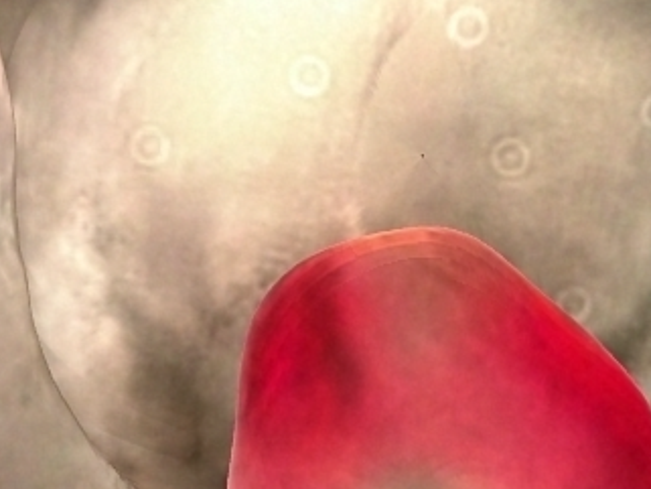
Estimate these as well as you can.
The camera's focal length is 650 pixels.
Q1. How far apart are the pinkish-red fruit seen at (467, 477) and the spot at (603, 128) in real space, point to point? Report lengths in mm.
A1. ~85 mm

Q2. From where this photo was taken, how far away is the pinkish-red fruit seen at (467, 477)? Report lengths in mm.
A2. ~97 mm

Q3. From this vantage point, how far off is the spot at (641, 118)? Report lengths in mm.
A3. ~140 mm

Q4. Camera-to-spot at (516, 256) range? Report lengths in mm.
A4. ~147 mm

